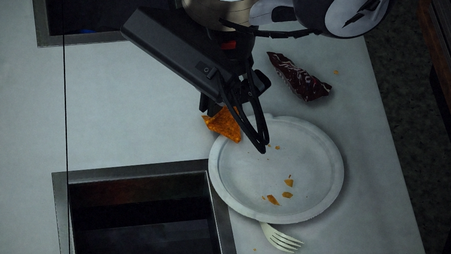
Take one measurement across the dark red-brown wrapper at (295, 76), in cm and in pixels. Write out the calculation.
Real size ~ 2.8 cm
Endpoints: (288, 87), (301, 68)
Size in the image = sqrt((301 - 288)**2 + (87 - 68)**2) = 23 px
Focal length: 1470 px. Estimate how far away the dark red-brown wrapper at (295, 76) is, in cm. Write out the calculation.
Distance from the camera = focal length * real size / size in the image = 1470 * 2.8 / 23 = 179.0 cm
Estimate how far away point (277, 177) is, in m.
1.64
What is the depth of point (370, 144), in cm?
167.6
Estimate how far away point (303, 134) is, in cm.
166.7
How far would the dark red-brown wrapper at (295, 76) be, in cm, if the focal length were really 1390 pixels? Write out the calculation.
Distance from the camera = focal length * real size / size in the image = 1390 * 2.8 / 23 = 169.2 cm
